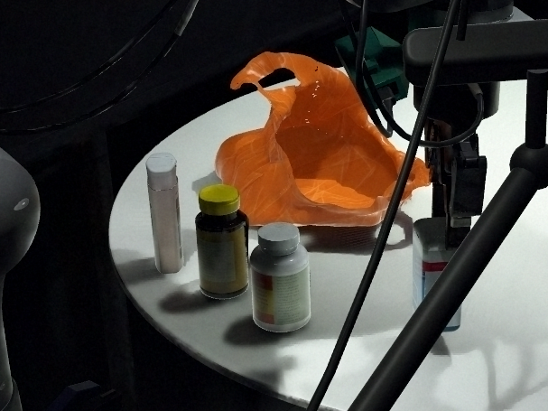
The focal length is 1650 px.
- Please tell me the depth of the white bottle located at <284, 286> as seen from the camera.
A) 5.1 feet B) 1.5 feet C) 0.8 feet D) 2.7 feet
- A
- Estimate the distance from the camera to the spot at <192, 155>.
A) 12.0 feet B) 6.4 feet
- B
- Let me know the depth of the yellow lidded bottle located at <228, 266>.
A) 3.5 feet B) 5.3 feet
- B
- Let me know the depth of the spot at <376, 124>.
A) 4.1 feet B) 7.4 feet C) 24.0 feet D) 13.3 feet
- A
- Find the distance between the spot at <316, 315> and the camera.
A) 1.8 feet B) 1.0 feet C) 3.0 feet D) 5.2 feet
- D
